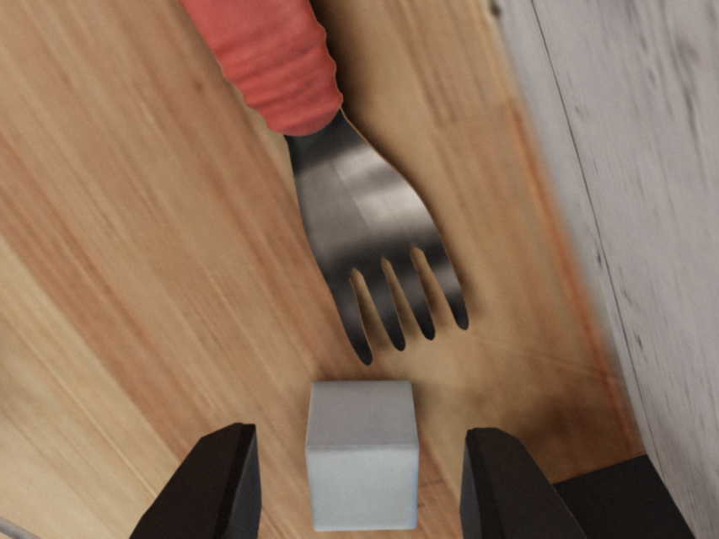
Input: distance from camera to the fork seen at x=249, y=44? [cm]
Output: 10.0
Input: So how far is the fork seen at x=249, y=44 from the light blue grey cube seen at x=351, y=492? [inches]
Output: 3.6
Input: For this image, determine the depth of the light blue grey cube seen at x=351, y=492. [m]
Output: 0.132
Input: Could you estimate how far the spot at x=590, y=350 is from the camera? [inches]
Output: 5.7
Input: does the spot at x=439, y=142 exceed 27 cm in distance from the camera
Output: no
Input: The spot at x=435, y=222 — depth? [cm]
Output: 13.0
